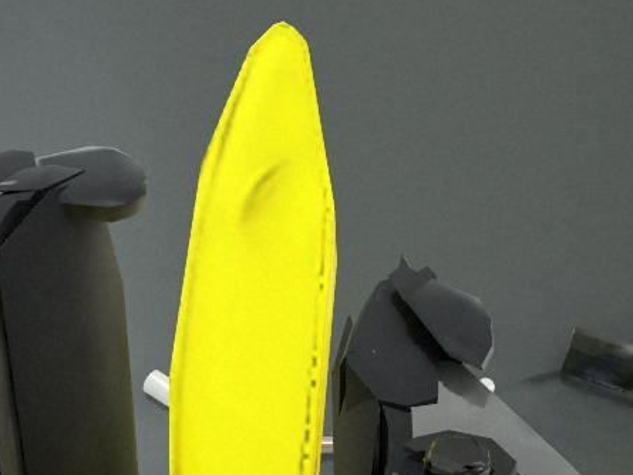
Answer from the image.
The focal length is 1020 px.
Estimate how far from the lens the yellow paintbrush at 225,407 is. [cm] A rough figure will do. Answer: 12 cm
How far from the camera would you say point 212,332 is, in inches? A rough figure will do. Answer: 5 in
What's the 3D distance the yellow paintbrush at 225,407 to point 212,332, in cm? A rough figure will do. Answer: 1 cm
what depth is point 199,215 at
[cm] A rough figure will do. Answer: 13 cm
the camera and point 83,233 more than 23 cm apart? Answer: No
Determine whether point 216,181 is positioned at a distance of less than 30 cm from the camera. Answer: Yes
